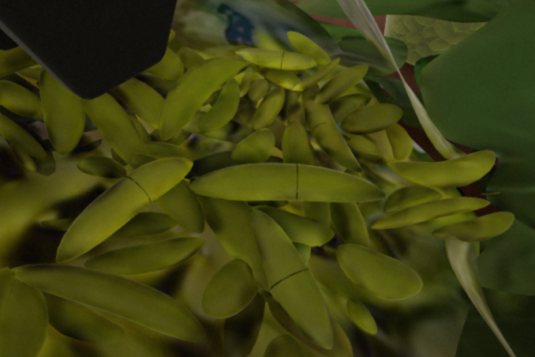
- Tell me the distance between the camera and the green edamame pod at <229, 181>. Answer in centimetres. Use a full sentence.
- The range from the camera to the green edamame pod at <229, 181> is 8.3 centimetres.
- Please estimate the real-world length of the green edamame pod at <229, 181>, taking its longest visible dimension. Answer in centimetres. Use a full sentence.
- The maximum extent of the green edamame pod at <229, 181> is roughly 2.8 centimetres.
